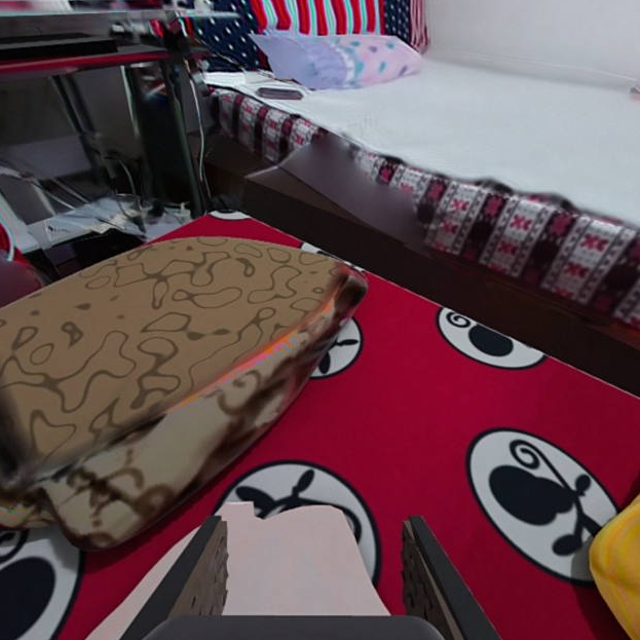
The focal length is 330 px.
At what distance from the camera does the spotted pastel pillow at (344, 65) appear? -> Around 133 centimetres.
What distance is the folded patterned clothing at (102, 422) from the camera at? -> That's 25 centimetres.
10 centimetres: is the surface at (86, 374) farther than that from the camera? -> yep
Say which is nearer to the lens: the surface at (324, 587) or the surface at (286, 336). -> Pretty sure it's the surface at (324, 587).
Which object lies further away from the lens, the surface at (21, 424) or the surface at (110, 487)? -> It would be the surface at (21, 424).
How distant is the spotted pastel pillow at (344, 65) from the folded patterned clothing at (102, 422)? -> I get 158 centimetres.
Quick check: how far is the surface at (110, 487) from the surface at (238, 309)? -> The distance is about 18 centimetres.
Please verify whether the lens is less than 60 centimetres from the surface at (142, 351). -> yep
